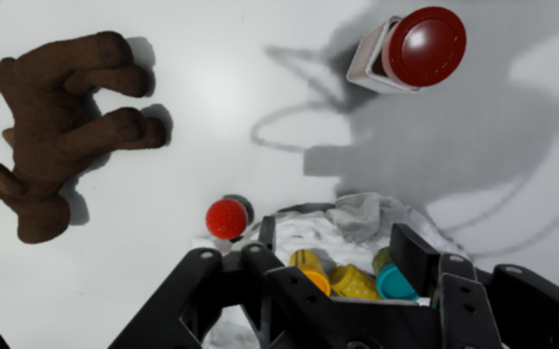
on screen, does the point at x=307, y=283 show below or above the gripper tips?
below

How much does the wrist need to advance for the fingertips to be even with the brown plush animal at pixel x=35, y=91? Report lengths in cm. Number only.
8.3

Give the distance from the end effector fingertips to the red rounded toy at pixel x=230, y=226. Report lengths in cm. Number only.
13.7

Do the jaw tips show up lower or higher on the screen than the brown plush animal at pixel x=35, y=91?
lower

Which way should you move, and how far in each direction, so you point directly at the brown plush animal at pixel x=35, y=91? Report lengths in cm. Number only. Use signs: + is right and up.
(-24.5, 8.9)

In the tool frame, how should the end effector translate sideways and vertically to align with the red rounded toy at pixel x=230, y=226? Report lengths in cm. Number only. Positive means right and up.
(-8.4, -4.3)

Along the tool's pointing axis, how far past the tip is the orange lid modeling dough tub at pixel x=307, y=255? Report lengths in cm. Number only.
12.0

